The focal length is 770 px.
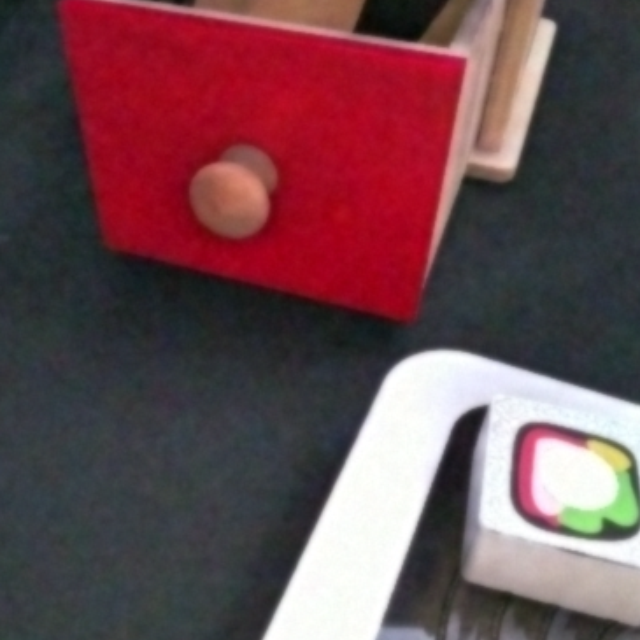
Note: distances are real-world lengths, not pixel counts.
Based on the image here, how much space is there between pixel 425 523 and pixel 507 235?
0.160 m

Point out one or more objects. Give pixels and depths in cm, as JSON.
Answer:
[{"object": "white block", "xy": [547, 486], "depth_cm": 15.9}]

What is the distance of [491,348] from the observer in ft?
0.864

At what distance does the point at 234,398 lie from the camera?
24.2 cm

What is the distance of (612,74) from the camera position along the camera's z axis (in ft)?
1.321

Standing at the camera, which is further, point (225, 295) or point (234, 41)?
point (225, 295)

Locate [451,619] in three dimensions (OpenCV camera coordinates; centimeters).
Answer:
(2.6, 6.1, 16.0)

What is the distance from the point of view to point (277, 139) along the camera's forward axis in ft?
0.727

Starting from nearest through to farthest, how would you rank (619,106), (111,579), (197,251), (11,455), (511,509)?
(511,509)
(111,579)
(11,455)
(197,251)
(619,106)

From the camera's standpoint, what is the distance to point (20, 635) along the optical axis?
0.185m

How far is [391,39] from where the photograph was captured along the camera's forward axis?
8.01 inches

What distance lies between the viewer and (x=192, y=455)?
22.6 centimetres

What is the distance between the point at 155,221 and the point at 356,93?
8.9 centimetres

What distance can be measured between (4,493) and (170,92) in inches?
4.89

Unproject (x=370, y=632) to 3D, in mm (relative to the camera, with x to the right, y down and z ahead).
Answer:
(10, 63, 157)

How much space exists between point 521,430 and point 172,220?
138mm

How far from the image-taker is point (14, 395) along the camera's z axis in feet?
0.780
